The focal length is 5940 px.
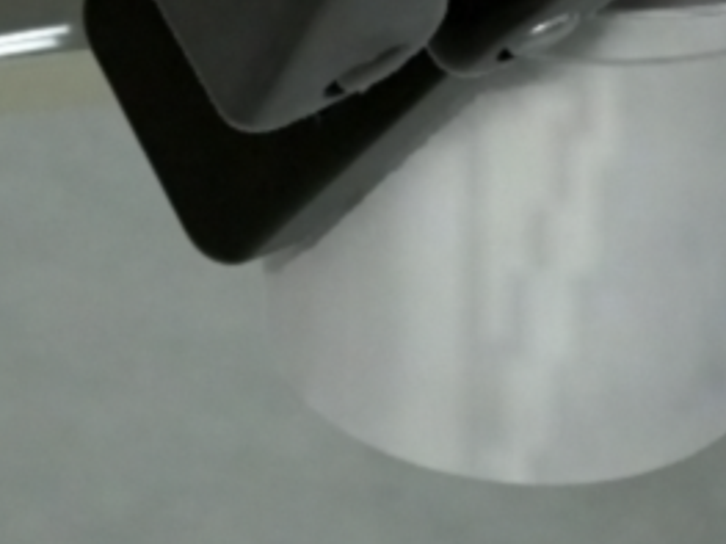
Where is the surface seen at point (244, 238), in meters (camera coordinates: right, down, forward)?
(-0.008, -0.002, 0.394)

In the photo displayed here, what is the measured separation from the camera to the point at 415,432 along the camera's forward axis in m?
0.409

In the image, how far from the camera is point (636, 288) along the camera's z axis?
0.400 m

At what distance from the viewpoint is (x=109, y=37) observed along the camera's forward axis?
0.399 m

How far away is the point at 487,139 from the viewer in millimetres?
391

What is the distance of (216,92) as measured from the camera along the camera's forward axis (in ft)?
1.133

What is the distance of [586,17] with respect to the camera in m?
0.366

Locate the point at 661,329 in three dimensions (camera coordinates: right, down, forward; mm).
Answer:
(20, 4, 403)

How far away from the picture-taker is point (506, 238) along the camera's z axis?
396mm

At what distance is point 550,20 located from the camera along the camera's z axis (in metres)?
0.361

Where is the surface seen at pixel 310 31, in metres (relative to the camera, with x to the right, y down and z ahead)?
(-0.003, -0.013, 0.331)

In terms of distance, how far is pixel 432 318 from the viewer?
402mm
